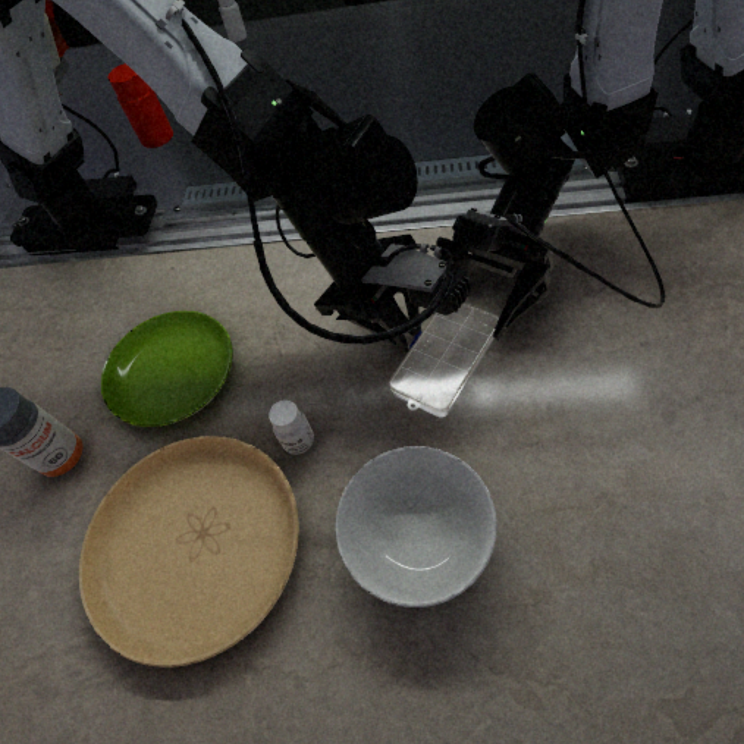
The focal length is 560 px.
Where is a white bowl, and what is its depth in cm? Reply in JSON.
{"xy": [421, 509], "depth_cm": 50.1}
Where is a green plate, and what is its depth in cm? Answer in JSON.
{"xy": [134, 383], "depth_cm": 63.0}
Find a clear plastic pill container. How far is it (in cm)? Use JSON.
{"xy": [429, 363], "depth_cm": 56.1}
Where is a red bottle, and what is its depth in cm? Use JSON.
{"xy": [122, 82], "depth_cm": 78.6}
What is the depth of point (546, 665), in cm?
43.1
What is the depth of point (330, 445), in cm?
55.7
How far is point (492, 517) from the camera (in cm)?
43.4
